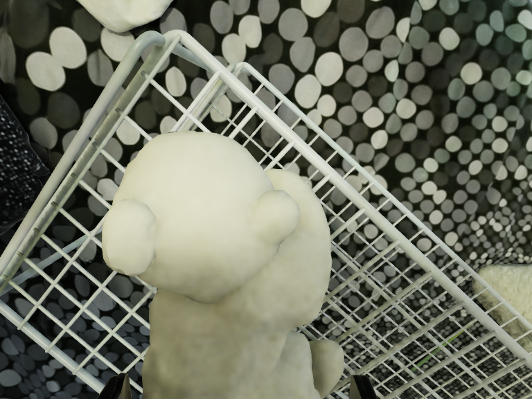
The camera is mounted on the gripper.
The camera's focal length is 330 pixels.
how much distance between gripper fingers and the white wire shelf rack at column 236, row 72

roughly 29.8 cm

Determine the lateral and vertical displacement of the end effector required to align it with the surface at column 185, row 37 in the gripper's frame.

The alignment correction needed for the surface at column 185, row 37 in the gripper's frame is 3.2 cm left and 15.2 cm up.

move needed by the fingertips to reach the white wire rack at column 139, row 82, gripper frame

Approximately 6.1 cm left, 13.0 cm up and 6.8 cm forward.

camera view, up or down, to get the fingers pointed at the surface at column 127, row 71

It's up.

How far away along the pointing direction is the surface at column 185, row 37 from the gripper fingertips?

Roughly 6.1 cm.

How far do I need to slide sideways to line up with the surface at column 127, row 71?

6.0 cm left or so.

